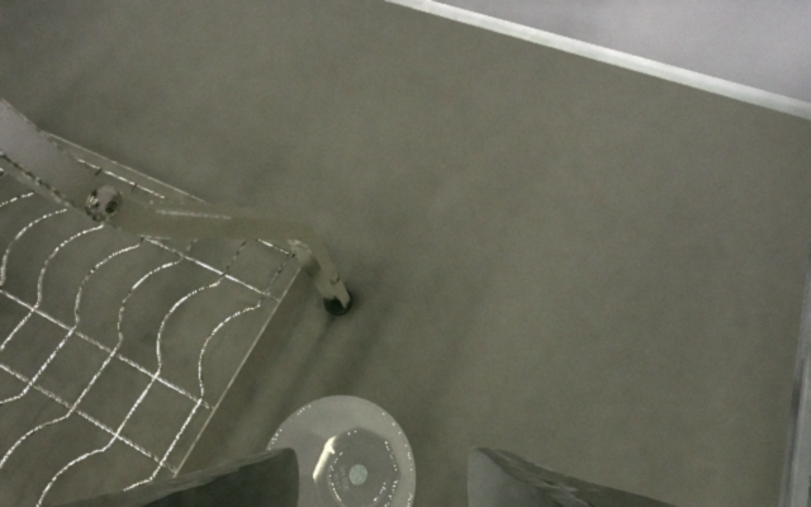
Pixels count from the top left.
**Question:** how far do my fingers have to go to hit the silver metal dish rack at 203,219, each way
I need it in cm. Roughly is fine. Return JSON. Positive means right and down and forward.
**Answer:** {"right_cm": -7, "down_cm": -1, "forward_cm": 9}

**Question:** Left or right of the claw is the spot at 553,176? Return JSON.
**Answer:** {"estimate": "right"}

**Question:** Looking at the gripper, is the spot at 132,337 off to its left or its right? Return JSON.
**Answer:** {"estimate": "left"}

